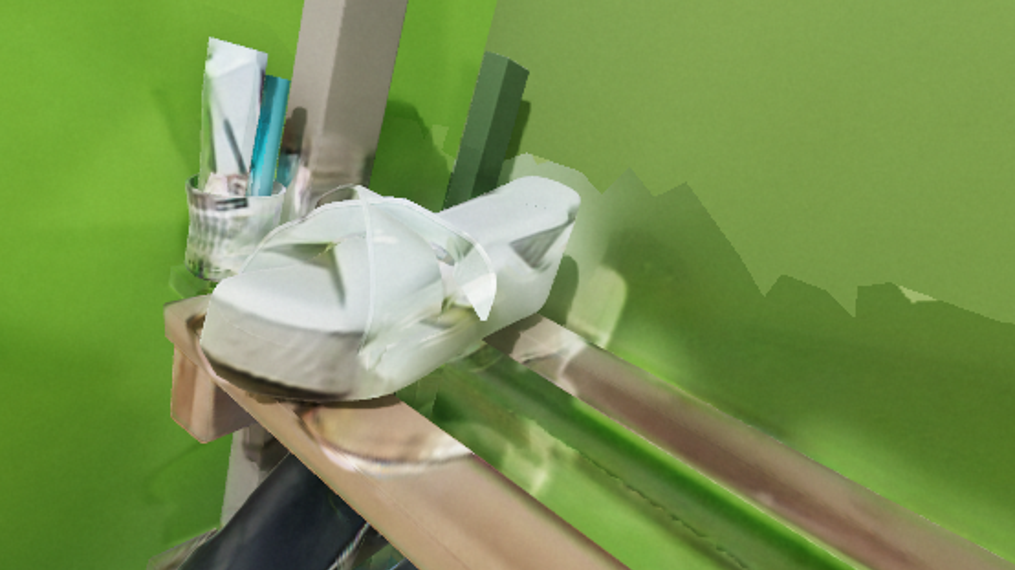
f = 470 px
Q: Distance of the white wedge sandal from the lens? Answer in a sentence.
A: The camera's distance to the white wedge sandal comes out to 224 millimeters.
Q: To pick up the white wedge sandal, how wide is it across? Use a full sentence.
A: The span of the white wedge sandal from edge to edge is 89 millimeters.
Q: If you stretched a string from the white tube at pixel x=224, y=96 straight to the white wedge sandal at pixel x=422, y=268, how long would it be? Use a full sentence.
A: The white tube at pixel x=224, y=96 and the white wedge sandal at pixel x=422, y=268 sit about 145 millimeters from each other.
